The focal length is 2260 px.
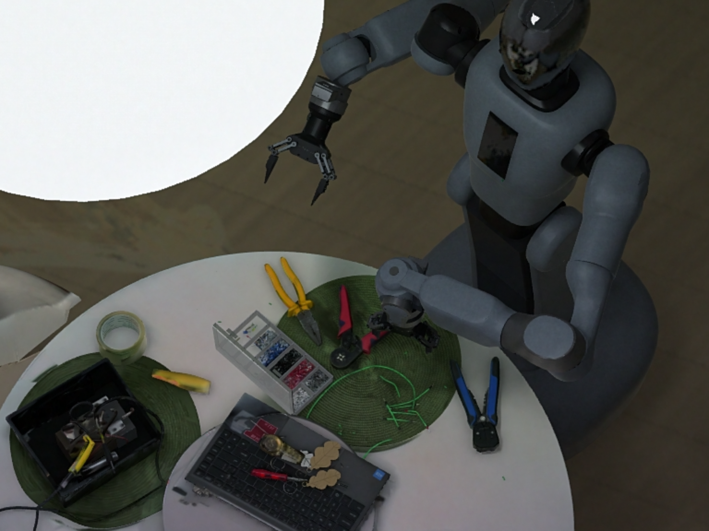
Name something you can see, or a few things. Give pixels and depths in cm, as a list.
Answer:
- black cable [108,458]: 429.6 cm
- clear tape roll [121,357]: 447.4 cm
- clear compartment box [265,380]: 439.1 cm
- blue wire stripper [479,429]: 442.0 cm

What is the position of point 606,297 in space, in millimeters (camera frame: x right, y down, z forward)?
(450, 57, 4026)

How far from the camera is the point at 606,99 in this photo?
4.11m

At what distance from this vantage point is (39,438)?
14.514ft

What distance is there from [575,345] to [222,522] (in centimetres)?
82.4

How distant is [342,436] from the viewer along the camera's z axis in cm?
443.9

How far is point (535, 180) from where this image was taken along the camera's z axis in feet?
13.73

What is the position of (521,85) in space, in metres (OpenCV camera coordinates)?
(0.297, -0.321, 4.012)

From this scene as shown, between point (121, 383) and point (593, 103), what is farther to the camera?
point (121, 383)

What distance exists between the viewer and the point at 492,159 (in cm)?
421.3

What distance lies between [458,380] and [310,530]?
0.44 meters

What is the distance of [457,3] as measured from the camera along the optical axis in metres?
4.30

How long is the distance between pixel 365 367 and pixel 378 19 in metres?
0.69

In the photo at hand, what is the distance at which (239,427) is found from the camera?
4.40 m

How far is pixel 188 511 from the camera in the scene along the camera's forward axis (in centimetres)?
433.4

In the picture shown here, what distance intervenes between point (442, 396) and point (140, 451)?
2.000 ft

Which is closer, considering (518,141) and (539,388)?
(518,141)

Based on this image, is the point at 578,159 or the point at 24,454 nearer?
the point at 578,159
